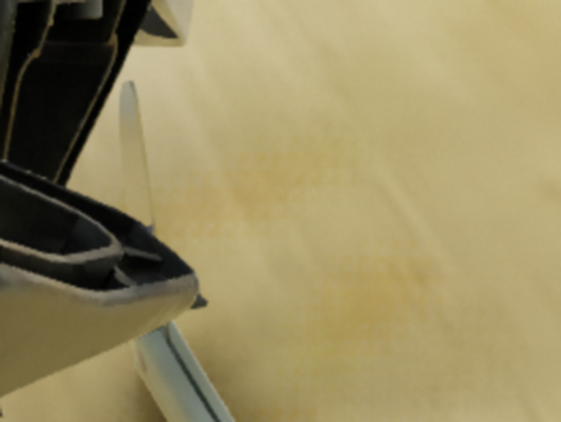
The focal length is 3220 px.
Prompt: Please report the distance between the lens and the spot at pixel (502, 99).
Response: Roughly 79 centimeters.

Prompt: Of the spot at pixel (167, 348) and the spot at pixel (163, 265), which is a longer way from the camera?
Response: The spot at pixel (167, 348).

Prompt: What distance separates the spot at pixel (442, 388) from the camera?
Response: Roughly 71 centimeters.

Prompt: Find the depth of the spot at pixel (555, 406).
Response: Roughly 70 centimeters.

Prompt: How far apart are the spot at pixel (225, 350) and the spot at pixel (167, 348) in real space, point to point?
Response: Roughly 3 centimeters.

